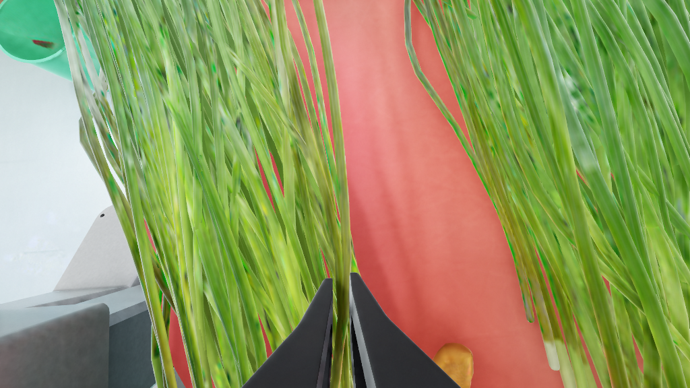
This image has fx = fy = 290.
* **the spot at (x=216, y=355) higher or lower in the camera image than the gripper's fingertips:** lower
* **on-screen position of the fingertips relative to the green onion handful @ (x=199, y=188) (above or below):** below
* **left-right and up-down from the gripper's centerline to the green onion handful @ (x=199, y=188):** 6 centimeters left, 3 centimeters up
